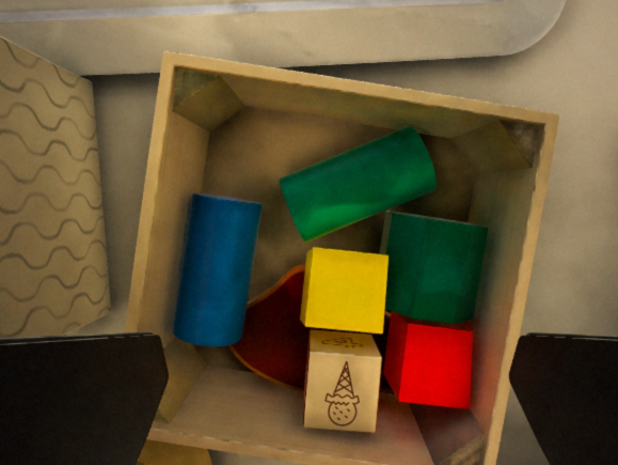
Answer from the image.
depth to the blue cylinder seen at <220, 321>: 18.2 cm
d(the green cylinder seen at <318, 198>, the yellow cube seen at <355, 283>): 3.6 cm
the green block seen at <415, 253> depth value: 16.8 cm
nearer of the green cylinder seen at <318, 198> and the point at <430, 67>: the green cylinder seen at <318, 198>
